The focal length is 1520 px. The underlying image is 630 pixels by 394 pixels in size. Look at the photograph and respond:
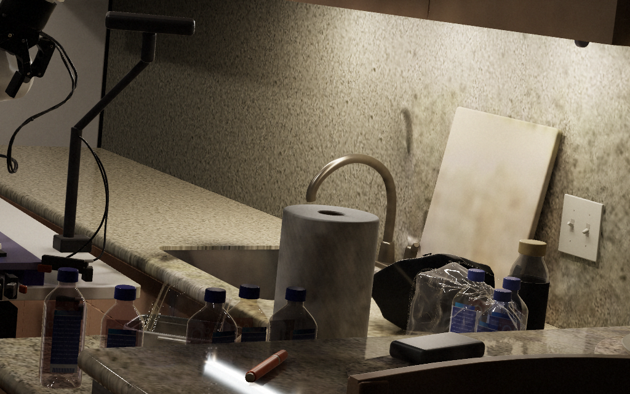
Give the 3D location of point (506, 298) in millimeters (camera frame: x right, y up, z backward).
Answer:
(305, -161, -2418)

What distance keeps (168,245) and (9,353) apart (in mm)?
1045

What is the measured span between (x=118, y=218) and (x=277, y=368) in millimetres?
1716

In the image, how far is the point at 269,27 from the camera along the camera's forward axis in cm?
399.4

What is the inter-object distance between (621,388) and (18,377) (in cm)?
92.3

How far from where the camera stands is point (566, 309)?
2.944m

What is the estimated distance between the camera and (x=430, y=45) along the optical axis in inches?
132.02

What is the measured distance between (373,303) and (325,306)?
29.40 inches

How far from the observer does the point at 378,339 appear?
2253 mm

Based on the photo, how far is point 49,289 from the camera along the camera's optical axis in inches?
110.64

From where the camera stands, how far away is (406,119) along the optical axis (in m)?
3.432

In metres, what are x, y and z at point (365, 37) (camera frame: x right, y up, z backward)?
(0.120, 0.376, -3.584)

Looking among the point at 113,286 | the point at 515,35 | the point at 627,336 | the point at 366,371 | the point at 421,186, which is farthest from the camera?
the point at 421,186

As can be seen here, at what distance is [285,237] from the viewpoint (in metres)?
2.304

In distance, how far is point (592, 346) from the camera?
7.693 feet

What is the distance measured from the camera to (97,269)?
300.9cm

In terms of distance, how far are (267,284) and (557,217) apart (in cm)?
83.7

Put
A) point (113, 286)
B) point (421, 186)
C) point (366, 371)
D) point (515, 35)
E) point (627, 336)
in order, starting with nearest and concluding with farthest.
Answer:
point (366, 371) < point (627, 336) < point (113, 286) < point (515, 35) < point (421, 186)

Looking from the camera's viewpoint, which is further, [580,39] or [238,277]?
[238,277]

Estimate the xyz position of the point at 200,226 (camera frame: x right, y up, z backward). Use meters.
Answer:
(-0.280, -0.071, -3.697)

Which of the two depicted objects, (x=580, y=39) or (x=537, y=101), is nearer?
(x=580, y=39)

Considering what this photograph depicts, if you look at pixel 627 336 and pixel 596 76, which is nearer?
pixel 627 336

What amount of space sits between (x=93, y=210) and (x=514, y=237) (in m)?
1.229
